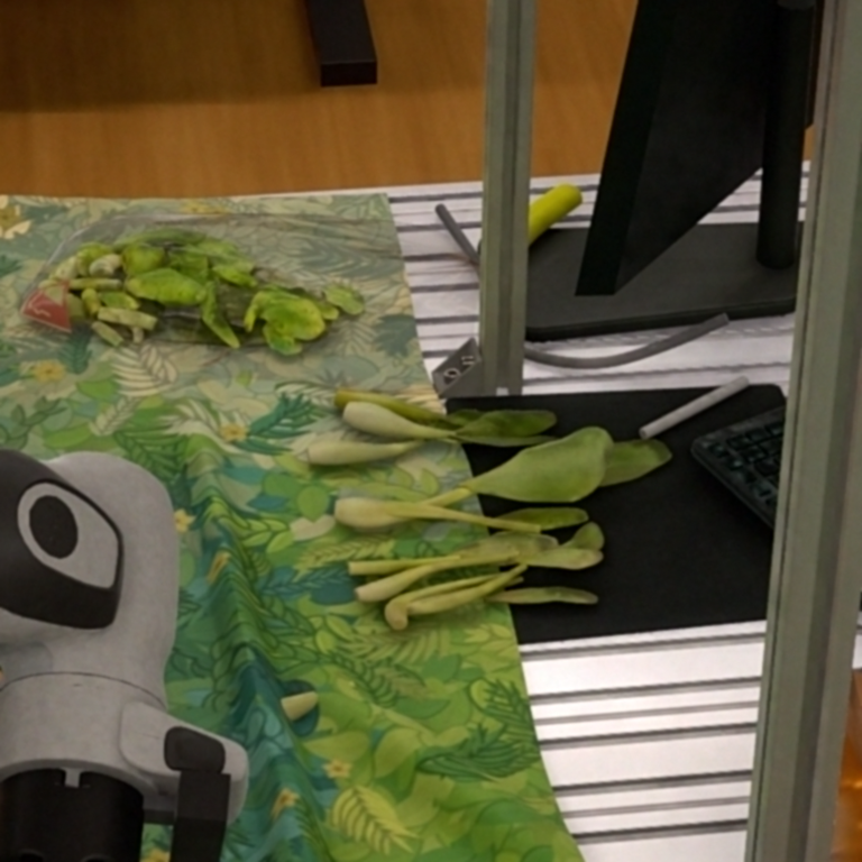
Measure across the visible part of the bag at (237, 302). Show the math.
Real span ≈ 32.5 cm
Edges: (20, 300), (477, 305)
Span in pixels = sqrt((477 - 20)^2 + (305 - 300)^2) = 457 px
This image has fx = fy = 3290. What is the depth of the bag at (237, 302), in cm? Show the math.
Distance = focal length * real span / span in pixels = 3290 * 32.5 / 457 = 234.0 cm
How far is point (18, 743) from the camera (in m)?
1.629
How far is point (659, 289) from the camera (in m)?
2.287
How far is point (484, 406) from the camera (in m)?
2.191
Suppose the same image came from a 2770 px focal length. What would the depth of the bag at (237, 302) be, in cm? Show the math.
Distance = focal length * real span / span in pixels = 2770 * 32.5 / 457 = 197.0 cm
